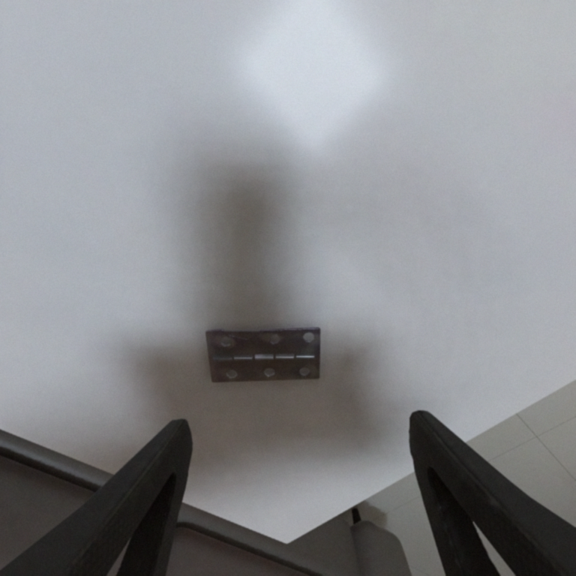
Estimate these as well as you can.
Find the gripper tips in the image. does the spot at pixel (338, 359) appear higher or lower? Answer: higher
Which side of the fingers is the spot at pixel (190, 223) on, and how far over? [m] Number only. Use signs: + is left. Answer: 0.04
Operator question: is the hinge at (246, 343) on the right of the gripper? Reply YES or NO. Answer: NO
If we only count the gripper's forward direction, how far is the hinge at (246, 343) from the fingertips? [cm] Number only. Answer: 4
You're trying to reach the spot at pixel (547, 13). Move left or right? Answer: right
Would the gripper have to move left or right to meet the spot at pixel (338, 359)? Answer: right
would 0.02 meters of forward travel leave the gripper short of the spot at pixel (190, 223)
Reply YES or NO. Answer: YES
